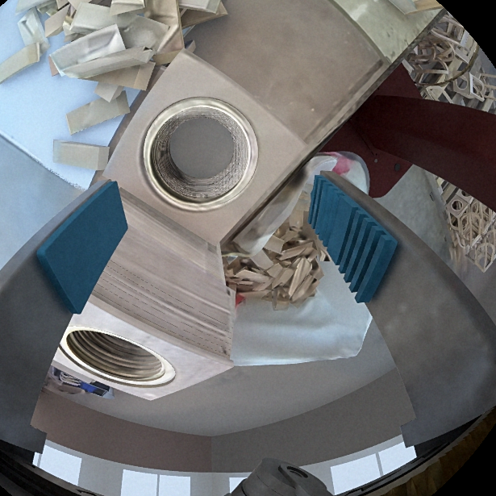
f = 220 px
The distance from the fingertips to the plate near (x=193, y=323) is 4 in.
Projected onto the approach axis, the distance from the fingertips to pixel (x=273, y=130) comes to 4 in.
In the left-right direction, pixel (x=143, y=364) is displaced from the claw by 3 in to the left.
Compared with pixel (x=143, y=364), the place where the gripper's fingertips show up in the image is higher.
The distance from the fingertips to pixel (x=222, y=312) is 4 in.
